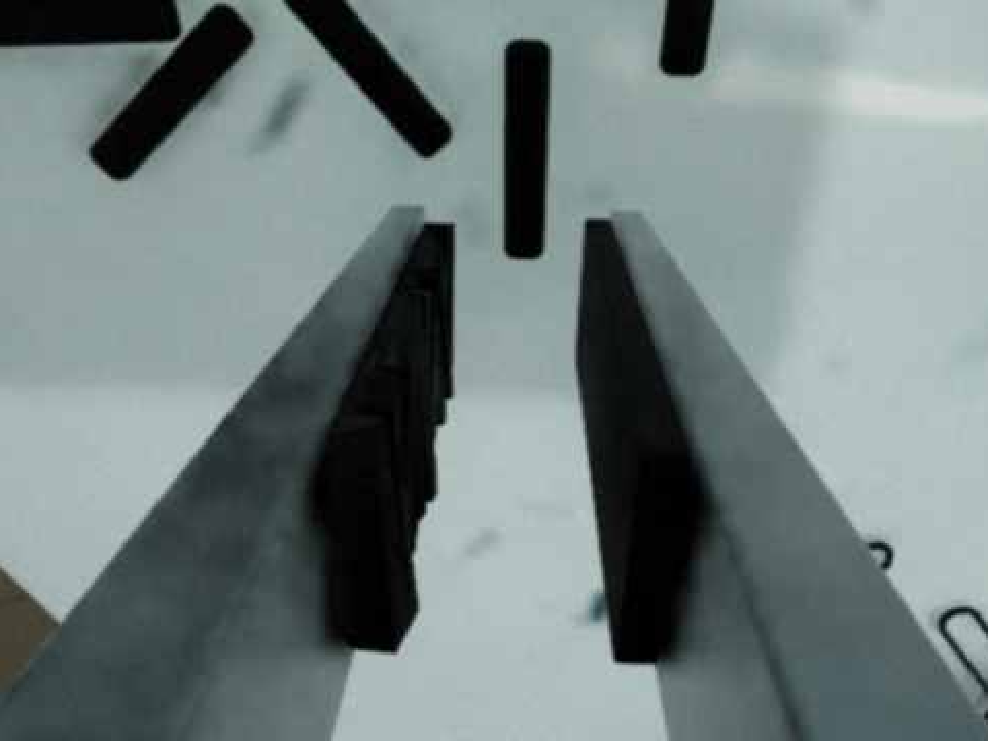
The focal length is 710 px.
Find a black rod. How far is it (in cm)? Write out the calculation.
Location: (527, 204)
Edge pixels: (527, 39), (527, 259)
Apparent size = 259 - 39 = 220 px
Real size ≈ 2.6 cm
Depth = focal length * real size / apparent size = 710 * 2.6 / 220 = 8.4 cm
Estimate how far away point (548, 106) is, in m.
0.083
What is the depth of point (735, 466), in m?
0.039
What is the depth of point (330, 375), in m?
0.047
